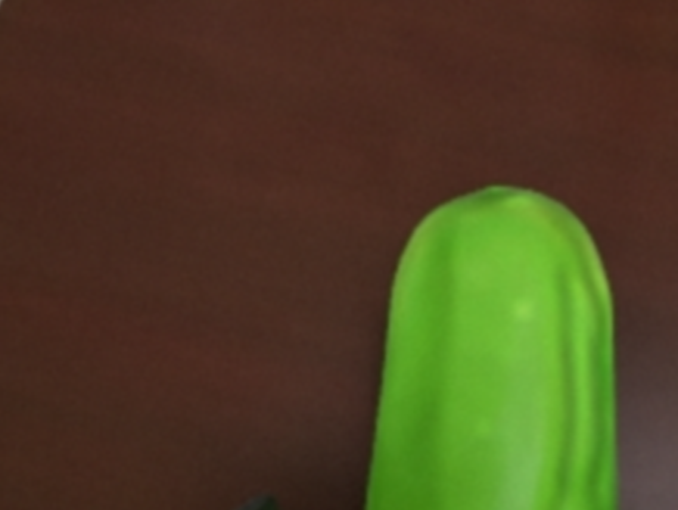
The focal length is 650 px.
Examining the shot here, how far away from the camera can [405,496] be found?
0.108 meters

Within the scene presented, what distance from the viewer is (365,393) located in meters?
0.159

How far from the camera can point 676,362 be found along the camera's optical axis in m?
0.146

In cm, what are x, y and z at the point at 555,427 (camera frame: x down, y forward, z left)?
(2.9, 10.1, -3.6)

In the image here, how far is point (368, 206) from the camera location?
0.181 meters

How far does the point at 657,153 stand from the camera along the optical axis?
0.171 meters

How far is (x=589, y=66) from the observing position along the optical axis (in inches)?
7.33

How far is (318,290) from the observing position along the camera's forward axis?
0.174m

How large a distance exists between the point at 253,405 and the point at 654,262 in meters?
0.109

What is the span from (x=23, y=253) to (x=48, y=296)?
0.050 feet

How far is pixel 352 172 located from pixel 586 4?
0.087 meters

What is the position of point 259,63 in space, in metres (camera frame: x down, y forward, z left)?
(-0.053, 0.207, 0.020)

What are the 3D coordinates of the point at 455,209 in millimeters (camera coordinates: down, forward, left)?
(-9, 132, -24)

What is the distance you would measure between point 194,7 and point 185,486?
0.141 metres

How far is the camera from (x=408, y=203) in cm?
17.9

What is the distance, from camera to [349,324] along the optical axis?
6.61 inches
